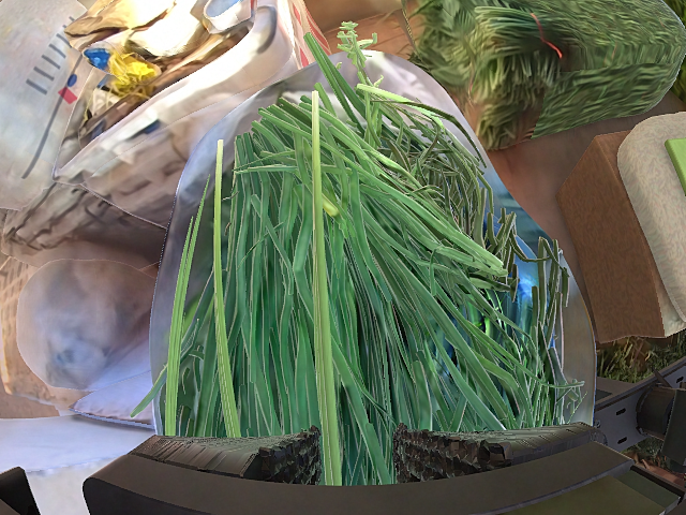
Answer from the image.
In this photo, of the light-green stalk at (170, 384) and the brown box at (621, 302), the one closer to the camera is the light-green stalk.
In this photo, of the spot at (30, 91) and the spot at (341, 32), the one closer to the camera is the spot at (341, 32).
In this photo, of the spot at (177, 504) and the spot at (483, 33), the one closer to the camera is the spot at (177, 504).
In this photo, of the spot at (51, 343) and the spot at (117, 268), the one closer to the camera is the spot at (51, 343).
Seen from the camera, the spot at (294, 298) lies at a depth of 0.226 m.
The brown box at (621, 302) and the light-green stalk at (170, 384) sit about 0.685 m from each other.
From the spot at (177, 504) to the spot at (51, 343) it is 0.833 m.
